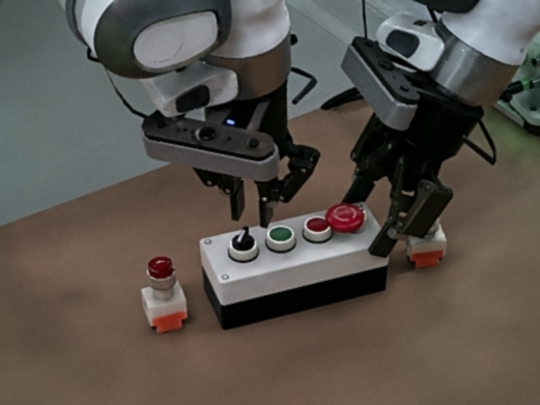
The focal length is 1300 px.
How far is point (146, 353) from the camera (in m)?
1.273
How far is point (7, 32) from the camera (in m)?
3.132
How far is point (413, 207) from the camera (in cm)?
123.1
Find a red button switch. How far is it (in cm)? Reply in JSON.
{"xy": [159, 296], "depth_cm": 127.2}
